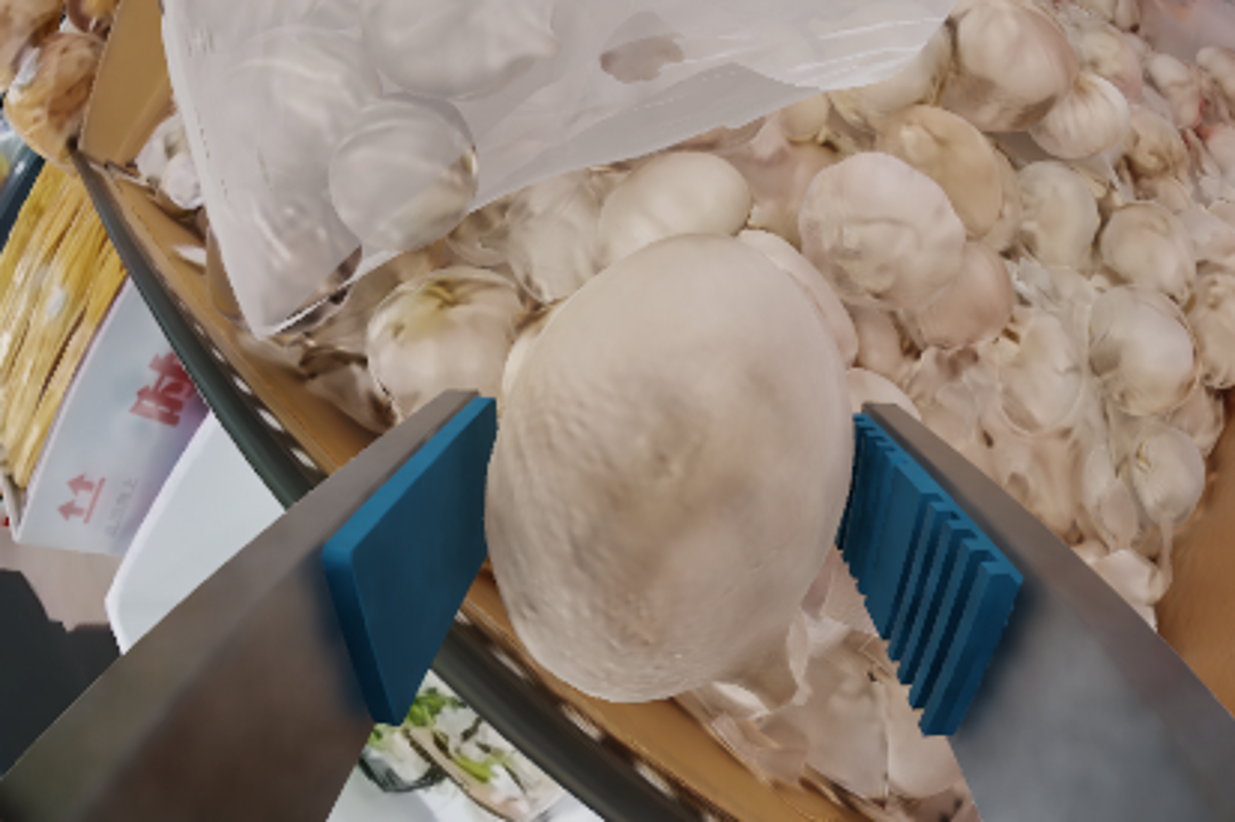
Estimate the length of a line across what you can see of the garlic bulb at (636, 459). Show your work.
True size ~ 4.4 cm
Endpoints: (499, 423), (842, 513)
Size in the image = sqrt((842 - 499)**2 + (513 - 423)**2) = 355 px
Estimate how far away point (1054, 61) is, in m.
0.132
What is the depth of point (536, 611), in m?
0.072
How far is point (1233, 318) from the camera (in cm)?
13.1
